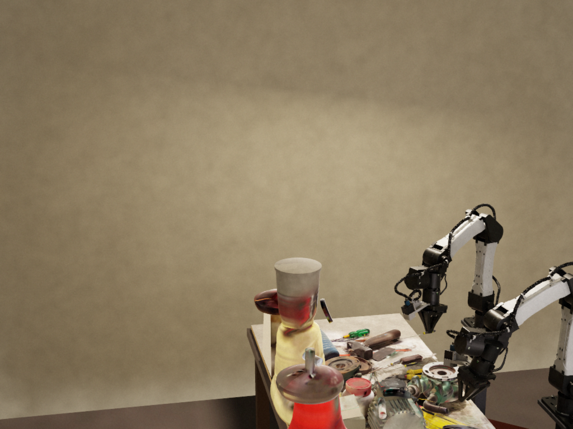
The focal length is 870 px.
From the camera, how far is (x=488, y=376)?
239.7 cm

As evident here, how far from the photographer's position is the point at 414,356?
290.2cm

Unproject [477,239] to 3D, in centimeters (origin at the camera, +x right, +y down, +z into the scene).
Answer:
(66.2, 8.8, 301.2)

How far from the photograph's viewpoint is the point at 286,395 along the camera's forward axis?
2175 mm

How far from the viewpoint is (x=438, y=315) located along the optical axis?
2.89 m

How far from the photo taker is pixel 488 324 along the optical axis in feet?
7.72

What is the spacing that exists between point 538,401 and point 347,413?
2.082ft

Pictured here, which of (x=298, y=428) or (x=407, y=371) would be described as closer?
(x=298, y=428)

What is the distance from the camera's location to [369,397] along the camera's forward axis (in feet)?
8.19

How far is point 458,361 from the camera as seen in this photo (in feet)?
7.98

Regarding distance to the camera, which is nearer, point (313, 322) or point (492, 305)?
point (313, 322)

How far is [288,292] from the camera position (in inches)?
99.17

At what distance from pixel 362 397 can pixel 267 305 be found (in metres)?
0.44

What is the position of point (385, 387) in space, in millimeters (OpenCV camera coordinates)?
(271, 477, 2389)

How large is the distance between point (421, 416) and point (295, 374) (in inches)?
15.28

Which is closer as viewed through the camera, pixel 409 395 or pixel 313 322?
pixel 409 395

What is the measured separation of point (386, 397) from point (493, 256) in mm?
849

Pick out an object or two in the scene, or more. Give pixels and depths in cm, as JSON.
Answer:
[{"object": "grey-topped tapered container", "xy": [299, 277], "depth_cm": 249.6}, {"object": "finned electric motor", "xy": [386, 409], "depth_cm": 234.9}, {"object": "hammer", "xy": [364, 347], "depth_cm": 293.4}]
